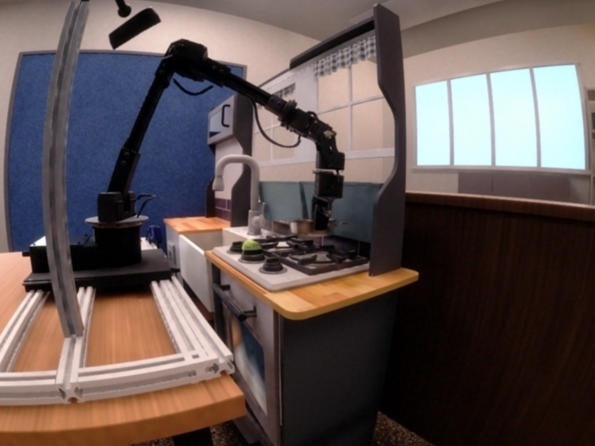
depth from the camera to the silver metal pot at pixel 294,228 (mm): 547
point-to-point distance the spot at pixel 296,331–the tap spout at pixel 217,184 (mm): 559
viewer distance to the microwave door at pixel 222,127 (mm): 1104
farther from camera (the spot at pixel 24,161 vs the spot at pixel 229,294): spot at pixel 24,161
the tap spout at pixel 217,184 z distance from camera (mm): 838
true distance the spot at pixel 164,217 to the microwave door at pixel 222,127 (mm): 518
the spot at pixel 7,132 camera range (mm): 782
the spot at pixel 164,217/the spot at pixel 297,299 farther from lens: spot at pixel 164,217
